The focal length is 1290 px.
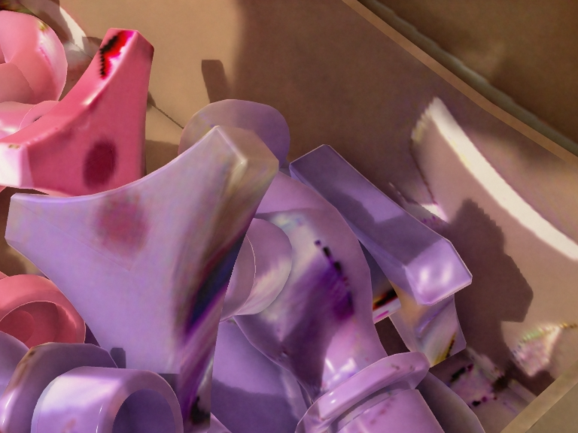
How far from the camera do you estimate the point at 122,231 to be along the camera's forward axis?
0.672 ft

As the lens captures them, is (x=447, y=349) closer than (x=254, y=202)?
No

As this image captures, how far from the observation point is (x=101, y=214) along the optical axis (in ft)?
0.680

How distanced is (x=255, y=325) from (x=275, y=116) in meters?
0.053

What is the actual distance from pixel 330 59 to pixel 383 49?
1.8 cm

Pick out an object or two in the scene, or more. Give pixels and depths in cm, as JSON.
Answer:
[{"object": "purple tap", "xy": [155, 291], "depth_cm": 20.1}]

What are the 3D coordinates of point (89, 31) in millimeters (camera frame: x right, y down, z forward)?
(-54, -50, 348)

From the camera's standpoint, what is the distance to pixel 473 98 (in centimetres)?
24.0

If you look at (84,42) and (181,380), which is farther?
(84,42)

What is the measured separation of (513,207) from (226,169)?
74mm

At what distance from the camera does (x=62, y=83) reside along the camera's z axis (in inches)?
12.39

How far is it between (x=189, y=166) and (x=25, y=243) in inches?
1.47

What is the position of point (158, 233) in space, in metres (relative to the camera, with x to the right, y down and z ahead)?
(-0.020, 0.003, 0.201)

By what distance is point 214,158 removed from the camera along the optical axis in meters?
0.195

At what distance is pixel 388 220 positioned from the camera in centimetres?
25.0

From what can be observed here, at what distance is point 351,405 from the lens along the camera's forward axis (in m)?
0.221

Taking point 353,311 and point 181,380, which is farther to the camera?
point 353,311

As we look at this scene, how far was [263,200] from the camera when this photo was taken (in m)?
0.235
